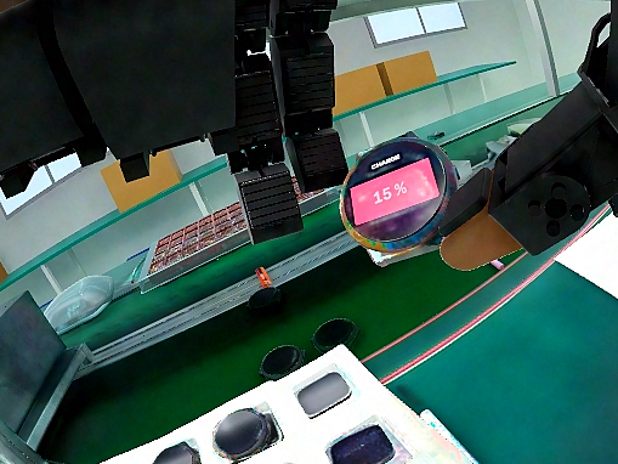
I'm checking: the watch at (x=391, y=190) further than 3 inches from the camera?
Options: No | Yes
Yes
Say which is more distant from the camera: the dark rounded rectangle at (x=358, y=460) or the grey conveyor rail at (x=250, y=283).
Options: the dark rounded rectangle | the grey conveyor rail
the grey conveyor rail
What is the distance between the grey conveyor rail at (x=250, y=283) and the dark rounded rectangle at (x=358, y=460), measured point to point?
Options: 10.4 inches | 6.5 inches | 16.8 inches
16.8 inches
Quick one: depth of the white paper sheet at (x=605, y=256)?
Options: 11.8 inches | 24.7 inches
11.8 inches
Which one is less deep in the scene, the point at (x=363, y=294) or the point at (x=214, y=284)?
Options: the point at (x=363, y=294) | the point at (x=214, y=284)
the point at (x=363, y=294)
i need the depth for the point at (x=483, y=416)
Options: 8.9 inches | 16.8 inches
8.9 inches
Which object lies further away from the lens, the point at (x=273, y=103) or the point at (x=11, y=334)?
Options: the point at (x=273, y=103) | the point at (x=11, y=334)
the point at (x=11, y=334)
What is the distance between the camera and the point at (x=26, y=345)?
Options: 25.9 inches | 9.7 inches | 15.9 inches
15.9 inches
